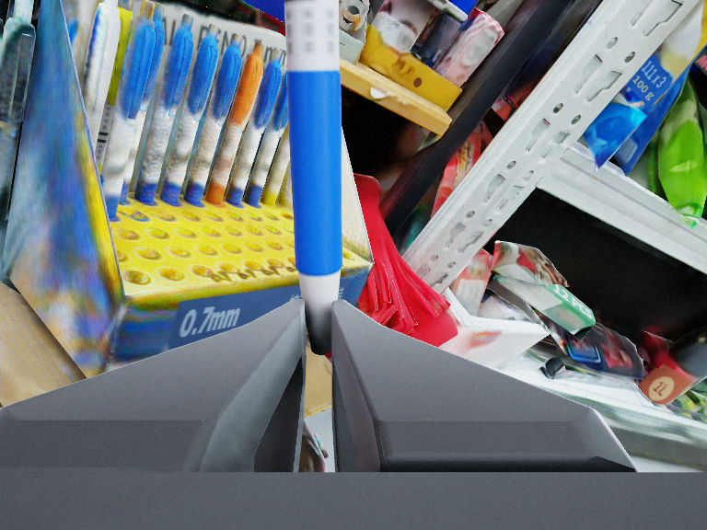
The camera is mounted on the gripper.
quick check: point (325, 386) or the blue white pen near (116, 151) closer to cam? Use a full sentence.
Answer:
Looking at point (325, 386) and the blue white pen near (116, 151), what sits nearer the lens is the blue white pen near (116, 151).
Depth reading at point (8, 2)? Use a full sentence.
Answer:
From the look of it, point (8, 2) is 20.3 cm from the camera.
How far is point (677, 272) from me, looking through this camera? Use a full sentence.
Answer:
From the viewpoint of this photo, point (677, 272) is 101.7 cm away.
Looking at this photo, what's the depth of point (34, 197)? Use a full sentence.
Answer:
From where the picture was taken, point (34, 197) is about 21.2 cm away.
distance camera point (263, 100)
Use a full sentence.
Answer:
Point (263, 100) is at a depth of 29.6 cm.
